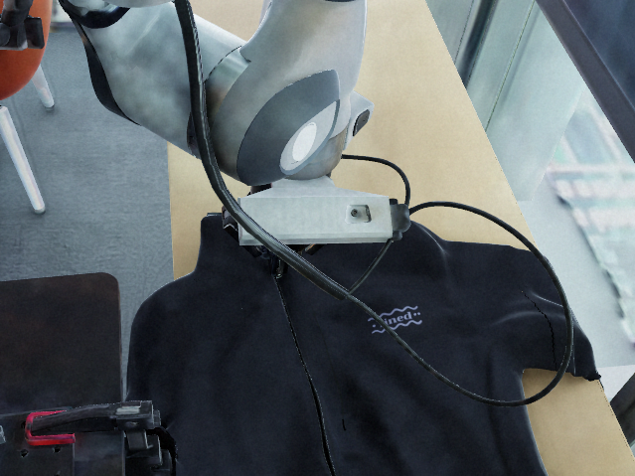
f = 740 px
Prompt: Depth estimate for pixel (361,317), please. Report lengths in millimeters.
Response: 822

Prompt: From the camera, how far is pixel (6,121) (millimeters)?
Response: 1682

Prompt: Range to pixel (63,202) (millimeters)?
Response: 1836

